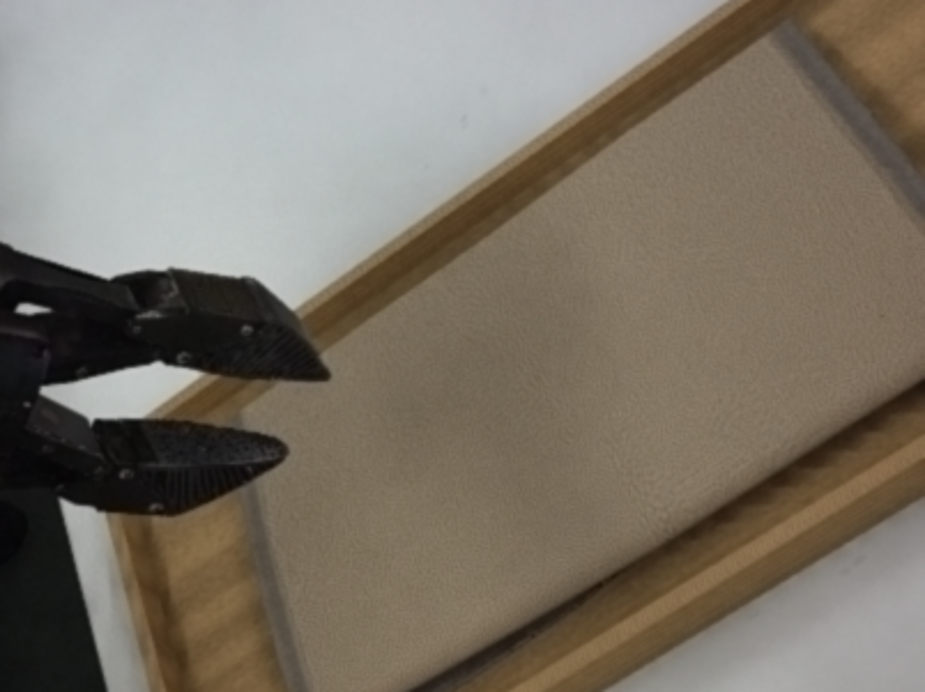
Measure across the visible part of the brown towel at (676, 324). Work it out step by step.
Real span ≈ 33.4 cm
Edges: (264, 613), (909, 161)
Span in the image = √((909 − 264)² + (613 − 161)²) = 788 px
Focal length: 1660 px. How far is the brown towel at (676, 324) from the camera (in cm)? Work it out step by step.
Depth = focal length × real span ÷ span in the image = 1660 × 33.4 ÷ 788 = 70.4 cm
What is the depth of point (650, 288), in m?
0.712
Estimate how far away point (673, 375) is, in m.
0.683
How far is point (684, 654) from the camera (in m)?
0.659
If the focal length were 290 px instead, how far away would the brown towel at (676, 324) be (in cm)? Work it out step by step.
Depth = focal length × real span ÷ span in the image = 290 × 33.4 ÷ 788 = 12.3 cm
